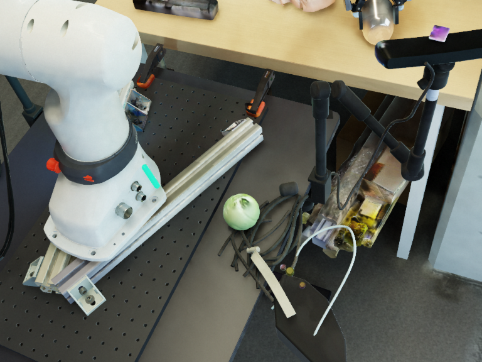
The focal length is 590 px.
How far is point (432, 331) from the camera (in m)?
1.64
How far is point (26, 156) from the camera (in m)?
1.20
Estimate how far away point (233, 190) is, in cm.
109.5
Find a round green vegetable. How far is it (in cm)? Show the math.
Location: (240, 213)
Edge pixels: (223, 211), (259, 211)
Size in the image = 259 - 223 = 36 px
True size ≈ 6.2 cm
Depth = focal length · true size / size in the image = 590 · 6.2 / 36 = 101.6 cm
